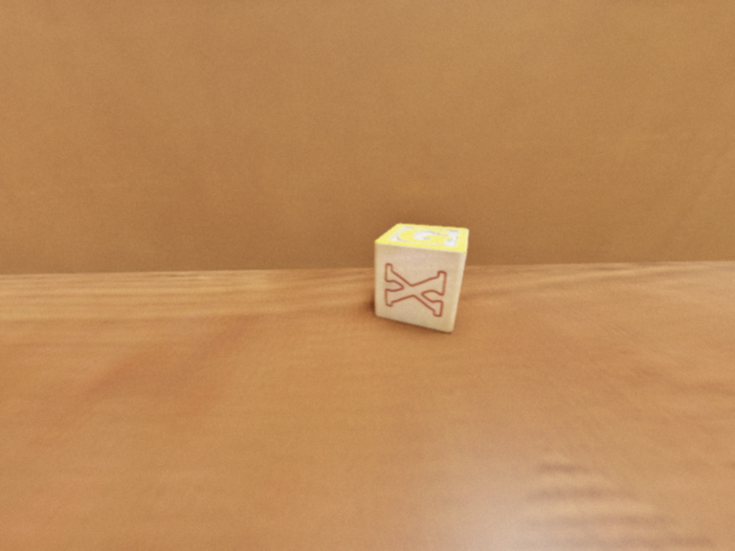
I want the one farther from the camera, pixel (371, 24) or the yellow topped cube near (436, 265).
Pixel (371, 24)

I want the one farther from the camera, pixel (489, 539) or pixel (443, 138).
Pixel (443, 138)

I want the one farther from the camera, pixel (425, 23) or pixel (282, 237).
Pixel (282, 237)

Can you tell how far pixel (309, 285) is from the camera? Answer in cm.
11.4 cm

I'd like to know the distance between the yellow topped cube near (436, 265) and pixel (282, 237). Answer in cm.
11.1 cm

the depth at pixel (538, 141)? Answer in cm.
11.5 cm

